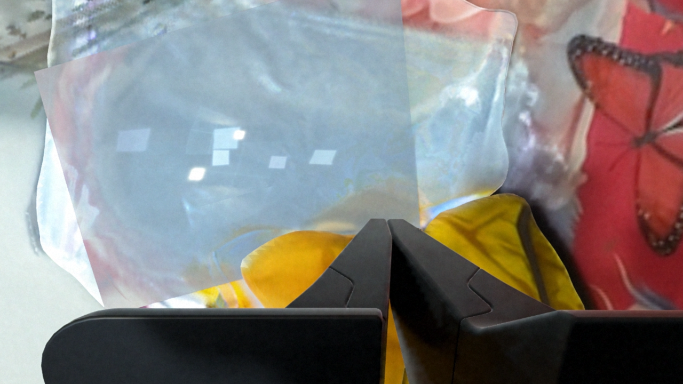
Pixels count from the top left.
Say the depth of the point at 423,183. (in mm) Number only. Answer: 276
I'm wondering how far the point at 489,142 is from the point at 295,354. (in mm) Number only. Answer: 253
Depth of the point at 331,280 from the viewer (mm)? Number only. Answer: 70
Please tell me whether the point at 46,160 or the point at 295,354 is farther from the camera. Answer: point at 46,160
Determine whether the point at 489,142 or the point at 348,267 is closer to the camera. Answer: point at 348,267
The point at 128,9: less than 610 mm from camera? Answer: Yep.
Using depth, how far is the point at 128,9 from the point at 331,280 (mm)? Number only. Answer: 286
